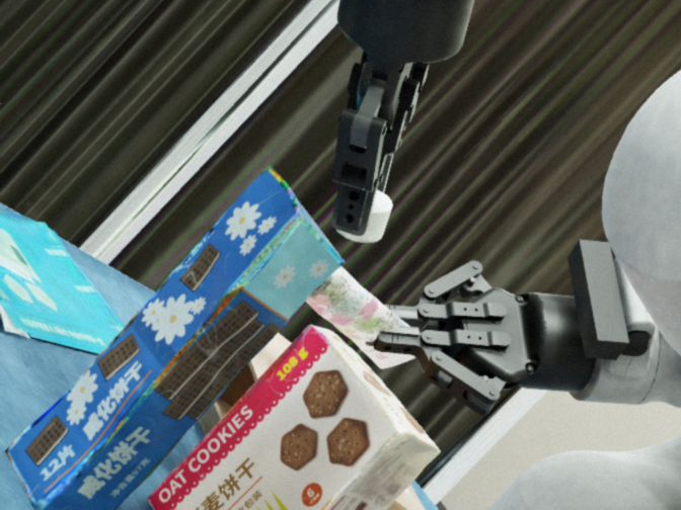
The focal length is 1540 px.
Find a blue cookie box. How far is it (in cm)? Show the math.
Location: (68, 445)
Edges: (131, 318), (218, 398)
Apparent size = sqrt((218 - 131)**2 + (398 - 318)**2) = 118 px
Real size ~ 6.3 cm
Depth = focal length * real size / apparent size = 1540 * 6.3 / 118 = 82.2 cm
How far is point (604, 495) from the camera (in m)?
0.513
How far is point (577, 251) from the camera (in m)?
1.177
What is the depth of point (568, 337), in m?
1.172
